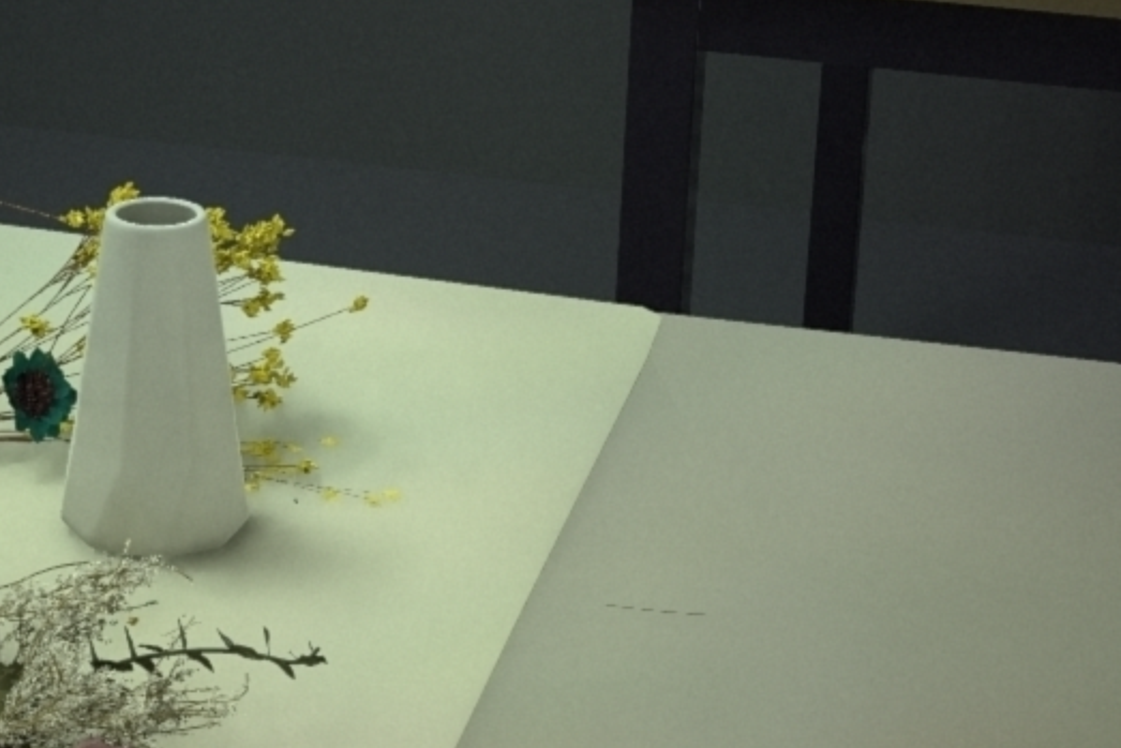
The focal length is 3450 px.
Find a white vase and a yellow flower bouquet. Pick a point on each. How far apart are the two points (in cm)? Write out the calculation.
White vase: at (168, 481), depth ≈ 138.7 cm
Yellow flower bouquet: at (22, 386), depth ≈ 147.4 cm
Offset in the image plane ≈ 7.8 cm
Depth offset = 147.4 − 138.7 = 8.7 cm
Straight-line distance = √(offset in the image plane² + depth offset²) = √(7.8² + 8.7²) = 11.7 cm
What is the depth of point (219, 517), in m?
1.403
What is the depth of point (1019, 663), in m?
1.335
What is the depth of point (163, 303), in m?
1.371
